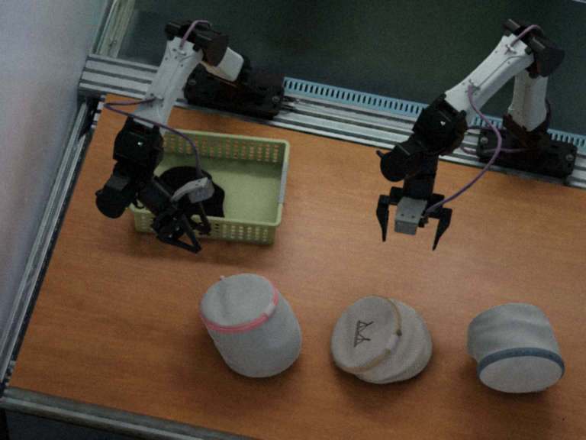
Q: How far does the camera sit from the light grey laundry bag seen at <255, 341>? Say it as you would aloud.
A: Fourteen feet.
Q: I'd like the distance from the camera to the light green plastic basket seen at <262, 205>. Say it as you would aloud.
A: Fourteen feet.
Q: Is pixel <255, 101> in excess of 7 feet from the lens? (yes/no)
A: Yes.
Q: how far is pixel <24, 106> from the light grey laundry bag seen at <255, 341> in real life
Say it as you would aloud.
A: Two feet.
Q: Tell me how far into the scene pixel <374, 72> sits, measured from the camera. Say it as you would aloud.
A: Fifteen feet.
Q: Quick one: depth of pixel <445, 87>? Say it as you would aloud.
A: Fifteen feet.
